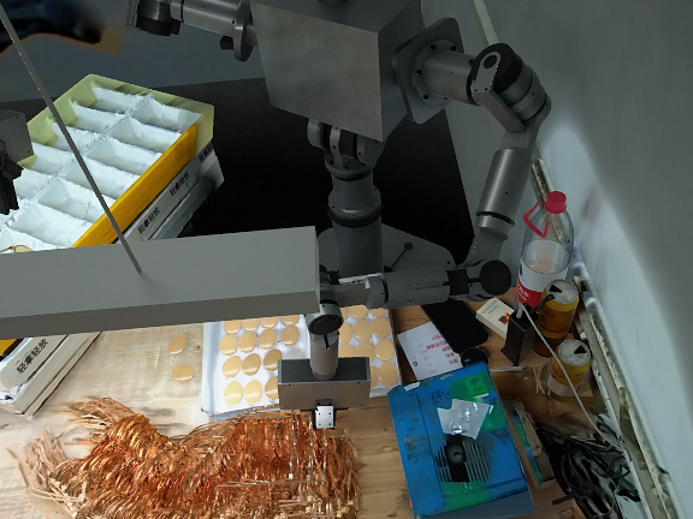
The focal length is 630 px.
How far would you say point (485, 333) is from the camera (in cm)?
128.7

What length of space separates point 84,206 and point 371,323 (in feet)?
2.227

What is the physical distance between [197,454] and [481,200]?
678 mm

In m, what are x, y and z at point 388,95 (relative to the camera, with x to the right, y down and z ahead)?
(0.082, -0.323, 1.233)

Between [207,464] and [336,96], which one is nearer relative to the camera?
[207,464]

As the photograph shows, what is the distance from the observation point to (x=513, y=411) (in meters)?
1.147

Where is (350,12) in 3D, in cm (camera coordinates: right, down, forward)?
(0.8, -45.7, 116.0)

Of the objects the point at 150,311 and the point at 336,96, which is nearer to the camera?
the point at 150,311

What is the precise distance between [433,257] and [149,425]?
3.600 feet

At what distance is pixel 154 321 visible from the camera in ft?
1.684

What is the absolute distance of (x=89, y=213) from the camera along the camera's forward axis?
1373 millimetres

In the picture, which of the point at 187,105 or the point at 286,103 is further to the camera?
the point at 187,105

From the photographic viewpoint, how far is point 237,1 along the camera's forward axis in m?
1.320

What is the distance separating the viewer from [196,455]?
115.1cm

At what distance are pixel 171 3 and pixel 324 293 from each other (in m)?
0.814

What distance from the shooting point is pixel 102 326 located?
51.5cm

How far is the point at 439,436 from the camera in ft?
3.463
